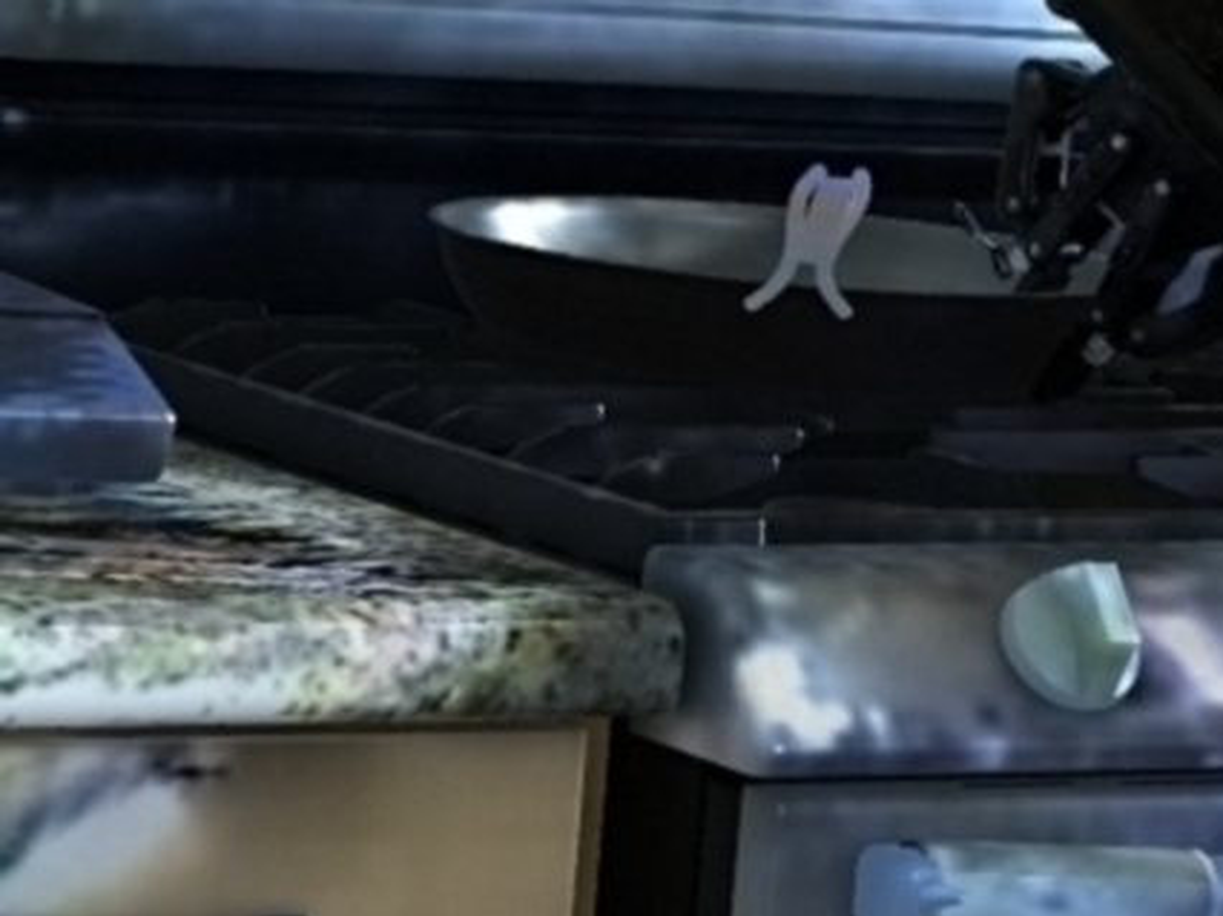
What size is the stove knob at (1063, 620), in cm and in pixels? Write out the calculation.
Actual span ≈ 4.9 cm
Opposite edges: (1047, 571), (1093, 708)
Apparent span = √((1093 - 1047)² + (708 - 571)²) = 145 px
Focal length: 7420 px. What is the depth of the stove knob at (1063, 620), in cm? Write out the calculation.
Depth = focal length · actual span / apparent span = 7420 · 4.9 / 145 = 250.7 cm
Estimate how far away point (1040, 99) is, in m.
2.698
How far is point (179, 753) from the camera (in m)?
2.321
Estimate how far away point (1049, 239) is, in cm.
270.1
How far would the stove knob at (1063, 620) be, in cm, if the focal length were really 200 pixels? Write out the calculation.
Depth = focal length · actual span / apparent span = 200 · 4.9 / 145 = 6.8 cm
